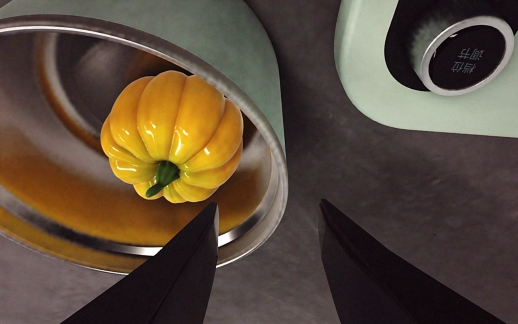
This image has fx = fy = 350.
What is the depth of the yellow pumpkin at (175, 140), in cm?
19.3
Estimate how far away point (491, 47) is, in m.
0.13
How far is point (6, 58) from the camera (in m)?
0.17
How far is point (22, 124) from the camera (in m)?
0.20
